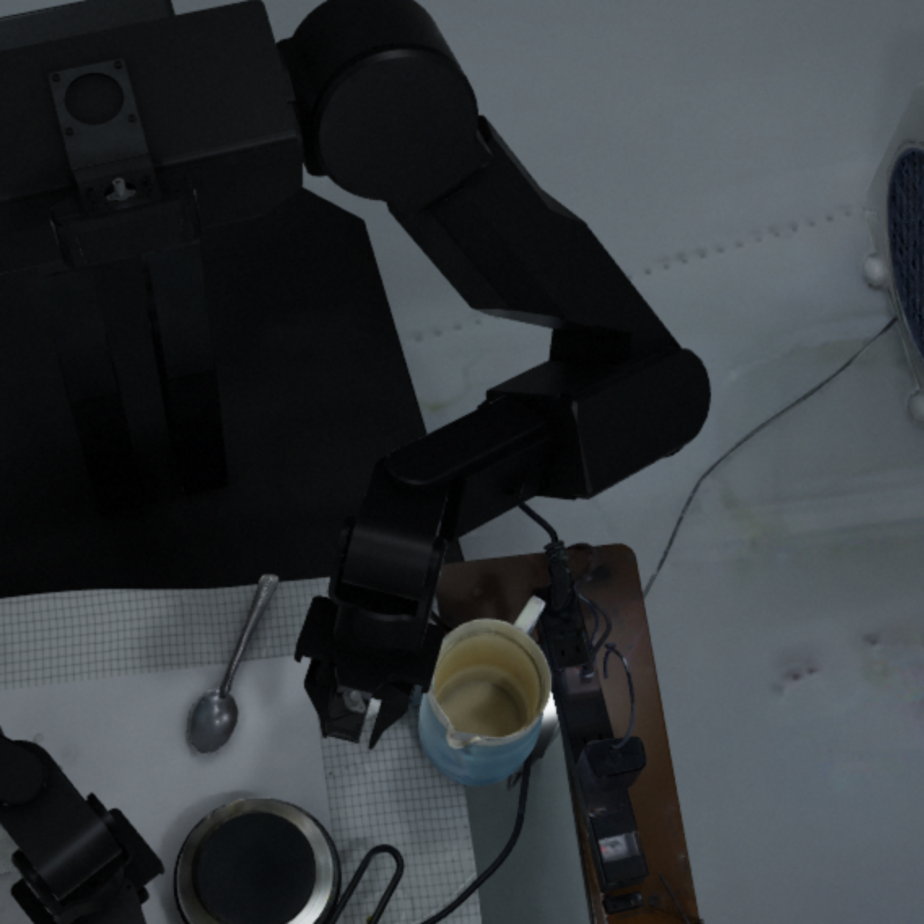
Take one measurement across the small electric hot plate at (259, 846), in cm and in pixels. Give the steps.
Actual size ≈ 13.7 cm
Opposite edges: (175, 901), (337, 852)
Size in the image = √((337 − 175)² + (901 − 852)²) = 169 px
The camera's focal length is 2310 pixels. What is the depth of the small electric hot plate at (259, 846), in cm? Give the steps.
Distance from the camera = focal length × actual size / size in the image = 2310 × 13.7 / 169 = 187.3 cm
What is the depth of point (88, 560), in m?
2.536
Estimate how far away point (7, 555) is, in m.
2.528
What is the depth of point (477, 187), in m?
1.694
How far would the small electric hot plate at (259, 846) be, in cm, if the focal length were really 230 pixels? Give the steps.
Distance from the camera = focal length × actual size / size in the image = 230 × 13.7 / 169 = 18.6 cm
